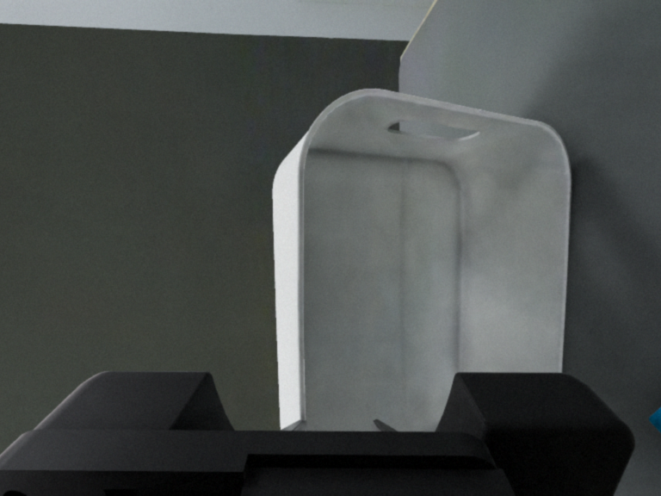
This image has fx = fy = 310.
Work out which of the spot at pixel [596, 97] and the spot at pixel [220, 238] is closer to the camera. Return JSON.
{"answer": "spot at pixel [596, 97]"}

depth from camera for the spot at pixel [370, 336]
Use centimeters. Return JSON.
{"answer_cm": 26.2}

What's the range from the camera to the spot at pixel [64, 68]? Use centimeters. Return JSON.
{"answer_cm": 65.6}

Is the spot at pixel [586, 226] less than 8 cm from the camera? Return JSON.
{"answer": false}

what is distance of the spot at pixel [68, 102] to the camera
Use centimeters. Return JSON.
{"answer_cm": 66.3}

